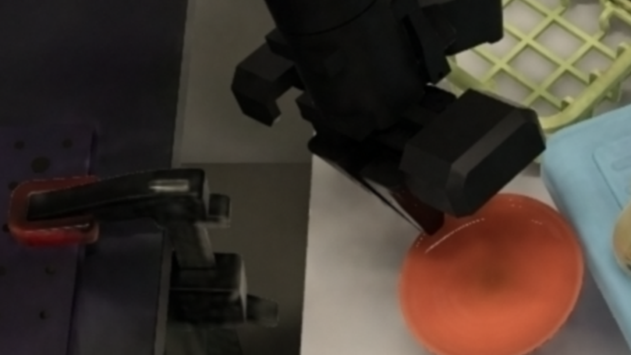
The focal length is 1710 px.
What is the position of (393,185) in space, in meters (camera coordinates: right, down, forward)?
(0.038, 0.004, 0.843)

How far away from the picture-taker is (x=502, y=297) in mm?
888

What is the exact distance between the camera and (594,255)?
866 millimetres

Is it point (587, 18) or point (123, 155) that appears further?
point (587, 18)

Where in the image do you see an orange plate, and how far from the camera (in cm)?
(514, 293), 88.7 cm

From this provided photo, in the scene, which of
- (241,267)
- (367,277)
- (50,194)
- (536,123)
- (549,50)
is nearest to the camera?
(536,123)

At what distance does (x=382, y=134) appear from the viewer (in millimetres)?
846

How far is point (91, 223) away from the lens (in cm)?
85.1

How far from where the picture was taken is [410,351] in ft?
3.132

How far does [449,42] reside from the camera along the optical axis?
0.846 m

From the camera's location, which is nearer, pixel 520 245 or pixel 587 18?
pixel 520 245

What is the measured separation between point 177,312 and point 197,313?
11 millimetres

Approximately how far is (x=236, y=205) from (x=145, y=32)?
0.865 metres

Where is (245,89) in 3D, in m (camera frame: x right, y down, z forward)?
(-0.037, -0.047, 0.910)

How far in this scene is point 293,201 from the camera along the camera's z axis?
1801 mm

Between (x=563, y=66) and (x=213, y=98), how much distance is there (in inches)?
28.86

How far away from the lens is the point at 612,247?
86.3 cm

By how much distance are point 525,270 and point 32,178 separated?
260 mm
